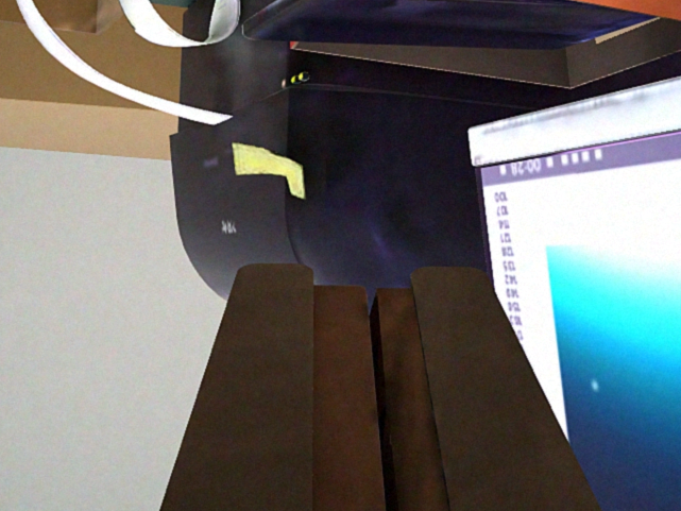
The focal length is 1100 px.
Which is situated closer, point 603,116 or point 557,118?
point 603,116

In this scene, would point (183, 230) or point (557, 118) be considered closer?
point (557, 118)

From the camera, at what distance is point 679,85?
329 mm

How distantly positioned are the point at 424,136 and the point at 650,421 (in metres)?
0.20

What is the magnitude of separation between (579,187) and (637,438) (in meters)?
0.09

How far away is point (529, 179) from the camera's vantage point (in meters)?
0.41

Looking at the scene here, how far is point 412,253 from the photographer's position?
1.708ft

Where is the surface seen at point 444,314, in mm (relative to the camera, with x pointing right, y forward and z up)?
(5, 58, -3)

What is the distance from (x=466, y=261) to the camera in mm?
532

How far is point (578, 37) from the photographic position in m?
0.48

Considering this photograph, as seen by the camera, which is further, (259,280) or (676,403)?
(676,403)

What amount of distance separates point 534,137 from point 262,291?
0.35m

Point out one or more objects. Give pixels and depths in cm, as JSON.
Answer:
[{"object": "black phone", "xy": [304, 11], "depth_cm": 40.0}, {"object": "white label roll", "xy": [224, 5], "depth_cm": 60.3}]

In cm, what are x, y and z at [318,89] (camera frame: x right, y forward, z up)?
(-1.0, 50.9, 7.7)

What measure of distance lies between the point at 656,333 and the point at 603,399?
40 mm

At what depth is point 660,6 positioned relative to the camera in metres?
0.41

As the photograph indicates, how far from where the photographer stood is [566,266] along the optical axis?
39.3 cm

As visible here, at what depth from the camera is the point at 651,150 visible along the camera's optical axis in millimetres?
345
